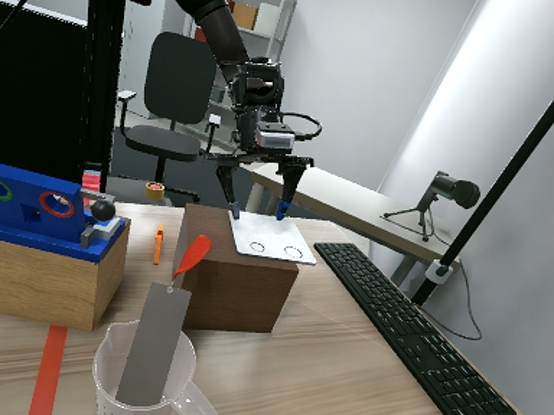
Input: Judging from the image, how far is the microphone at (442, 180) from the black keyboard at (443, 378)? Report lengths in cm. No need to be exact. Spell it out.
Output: Sixty-four centimetres
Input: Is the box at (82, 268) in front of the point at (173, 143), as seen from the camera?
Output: Yes
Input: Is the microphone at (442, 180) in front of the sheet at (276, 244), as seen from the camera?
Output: No
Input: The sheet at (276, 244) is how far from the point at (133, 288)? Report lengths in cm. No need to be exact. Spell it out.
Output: Twenty-three centimetres
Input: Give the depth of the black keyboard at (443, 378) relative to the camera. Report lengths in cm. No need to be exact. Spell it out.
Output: Fifty centimetres
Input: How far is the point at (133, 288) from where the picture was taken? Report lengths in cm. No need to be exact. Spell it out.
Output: Forty-five centimetres
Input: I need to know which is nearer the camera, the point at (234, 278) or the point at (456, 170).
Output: The point at (234, 278)
